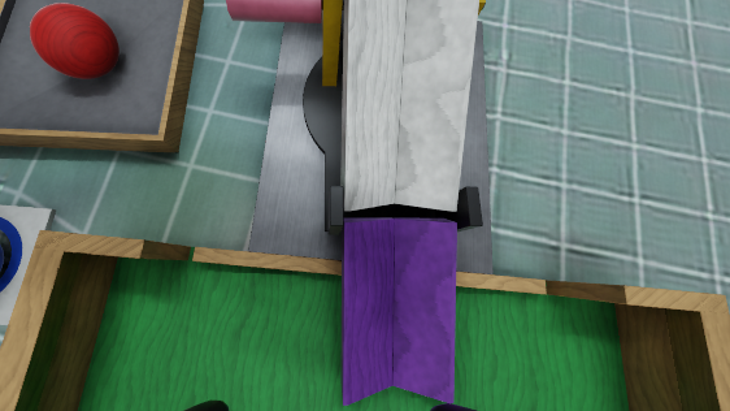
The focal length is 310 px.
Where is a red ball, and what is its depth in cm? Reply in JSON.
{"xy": [95, 51], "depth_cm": 17.9}
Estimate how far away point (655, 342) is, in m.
0.16
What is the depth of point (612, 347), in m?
0.17
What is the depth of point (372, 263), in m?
0.15
